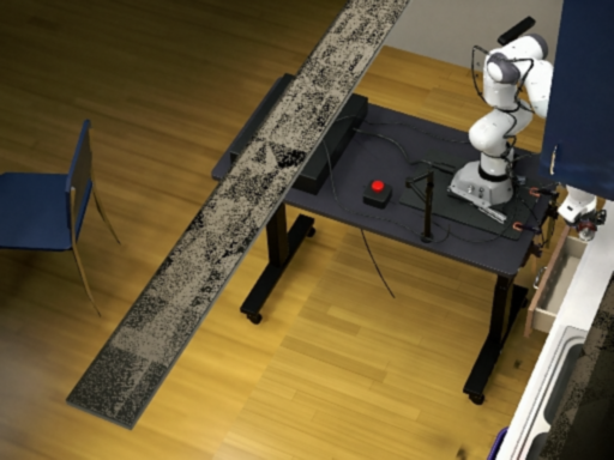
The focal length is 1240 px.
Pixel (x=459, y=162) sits 15ft from the camera.
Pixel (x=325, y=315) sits 17ft from the camera.
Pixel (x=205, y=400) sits 17ft from the camera.
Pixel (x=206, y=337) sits 17ft from the camera.
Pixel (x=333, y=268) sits 18ft from the camera.
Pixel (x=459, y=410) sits 16ft from the camera.
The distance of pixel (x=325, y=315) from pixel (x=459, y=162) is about 3ft.
